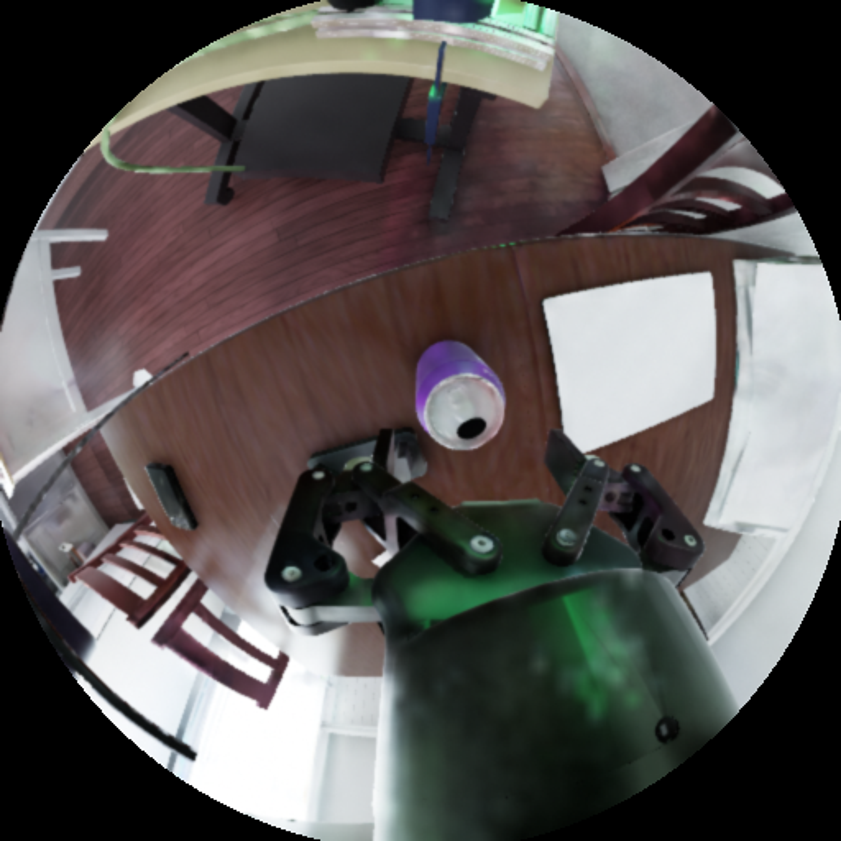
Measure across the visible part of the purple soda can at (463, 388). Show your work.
True span ≈ 6.3 cm
Edges: (424, 428), (487, 365)
Apparent span = √((487 - 424)² + (428 - 365)²) = 89 px
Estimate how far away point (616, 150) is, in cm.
66.9
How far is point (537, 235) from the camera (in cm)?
87.3
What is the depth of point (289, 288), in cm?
94.6
